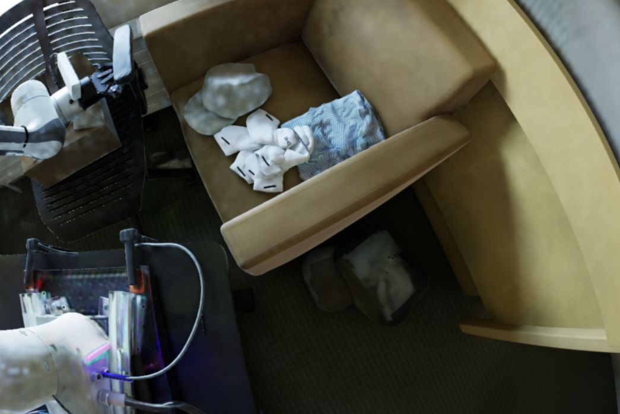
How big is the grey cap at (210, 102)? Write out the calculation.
Physical span ≈ 25.6 cm
Edges: (185, 119), (257, 73)
Span in the image = sqrt((257 - 185)^2 + (119 - 73)^2) = 85 px
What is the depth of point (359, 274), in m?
1.106
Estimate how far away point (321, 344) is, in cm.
114.7
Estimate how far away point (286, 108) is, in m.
0.956
